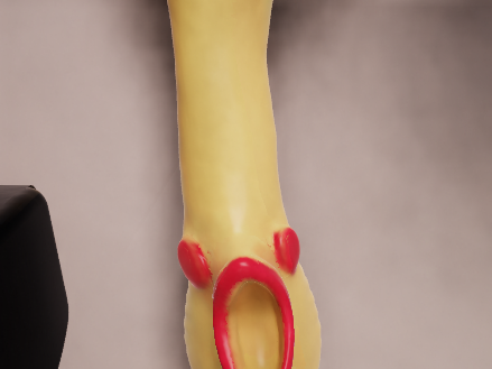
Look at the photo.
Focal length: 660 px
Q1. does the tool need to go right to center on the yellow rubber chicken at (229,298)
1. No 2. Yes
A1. 1. No

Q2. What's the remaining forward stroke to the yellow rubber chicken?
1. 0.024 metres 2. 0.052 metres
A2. 2. 0.052 metres

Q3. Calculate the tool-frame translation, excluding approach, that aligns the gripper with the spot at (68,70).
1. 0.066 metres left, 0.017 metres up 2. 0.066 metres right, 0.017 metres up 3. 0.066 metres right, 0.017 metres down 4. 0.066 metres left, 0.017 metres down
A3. 4. 0.066 metres left, 0.017 metres down

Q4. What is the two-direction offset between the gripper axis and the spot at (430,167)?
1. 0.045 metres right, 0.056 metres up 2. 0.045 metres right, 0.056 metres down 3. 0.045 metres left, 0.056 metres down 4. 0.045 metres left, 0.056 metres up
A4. 2. 0.045 metres right, 0.056 metres down

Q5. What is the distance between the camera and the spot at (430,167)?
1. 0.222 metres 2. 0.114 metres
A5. 1. 0.222 metres

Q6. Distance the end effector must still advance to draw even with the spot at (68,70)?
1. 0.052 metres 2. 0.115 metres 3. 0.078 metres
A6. 2. 0.115 metres

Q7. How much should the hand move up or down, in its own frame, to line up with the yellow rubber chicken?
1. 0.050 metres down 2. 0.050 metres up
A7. 1. 0.050 metres down

